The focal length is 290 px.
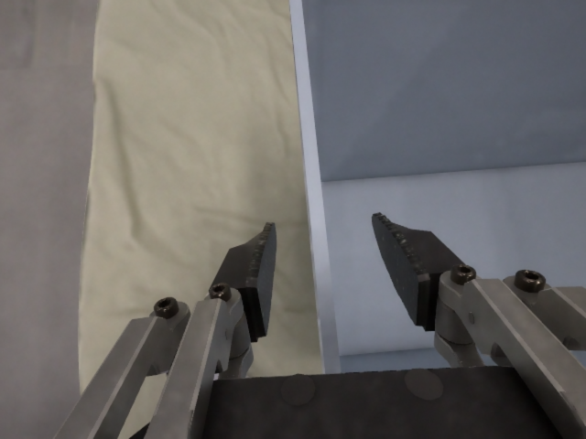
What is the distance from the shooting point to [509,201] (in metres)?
0.456

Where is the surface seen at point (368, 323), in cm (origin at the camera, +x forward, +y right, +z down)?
(42.0, 11.1, 15.3)

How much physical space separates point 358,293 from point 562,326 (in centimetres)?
38.9

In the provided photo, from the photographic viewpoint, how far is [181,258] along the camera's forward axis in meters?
0.442

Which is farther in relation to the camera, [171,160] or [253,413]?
[171,160]

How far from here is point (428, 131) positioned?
0.336 metres

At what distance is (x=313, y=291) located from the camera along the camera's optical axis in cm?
43.4

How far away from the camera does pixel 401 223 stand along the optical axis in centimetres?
44.8

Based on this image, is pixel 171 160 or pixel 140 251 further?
pixel 171 160

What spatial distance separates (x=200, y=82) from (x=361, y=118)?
33.5 centimetres

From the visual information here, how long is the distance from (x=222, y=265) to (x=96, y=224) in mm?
459

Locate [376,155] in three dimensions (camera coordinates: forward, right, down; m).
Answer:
(0.384, 0.113, -0.087)

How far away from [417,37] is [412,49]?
0.034 ft

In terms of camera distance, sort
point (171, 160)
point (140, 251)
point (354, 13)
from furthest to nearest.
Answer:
point (171, 160) > point (140, 251) > point (354, 13)

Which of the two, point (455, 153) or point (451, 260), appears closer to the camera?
point (451, 260)

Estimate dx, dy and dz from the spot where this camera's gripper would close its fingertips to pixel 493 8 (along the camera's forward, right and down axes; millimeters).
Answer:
(52, 120, -145)

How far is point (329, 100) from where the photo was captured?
0.267m

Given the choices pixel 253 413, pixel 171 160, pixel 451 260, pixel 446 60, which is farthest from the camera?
pixel 171 160

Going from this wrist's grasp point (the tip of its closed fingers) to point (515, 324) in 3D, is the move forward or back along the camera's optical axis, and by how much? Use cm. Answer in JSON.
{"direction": "back", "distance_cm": 9.1}

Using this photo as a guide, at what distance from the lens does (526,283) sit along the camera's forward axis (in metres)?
0.064

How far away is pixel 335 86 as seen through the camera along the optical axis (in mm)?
250

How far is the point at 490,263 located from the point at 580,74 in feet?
0.884

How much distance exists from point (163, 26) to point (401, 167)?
19.41 inches

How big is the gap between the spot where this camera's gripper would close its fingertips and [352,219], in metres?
0.320

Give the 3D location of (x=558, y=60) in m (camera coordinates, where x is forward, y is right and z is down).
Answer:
(0.243, 0.226, -0.135)

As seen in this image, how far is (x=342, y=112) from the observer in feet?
0.944

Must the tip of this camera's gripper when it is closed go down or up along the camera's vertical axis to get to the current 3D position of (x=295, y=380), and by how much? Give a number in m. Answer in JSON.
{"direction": "down", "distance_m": 0.024}
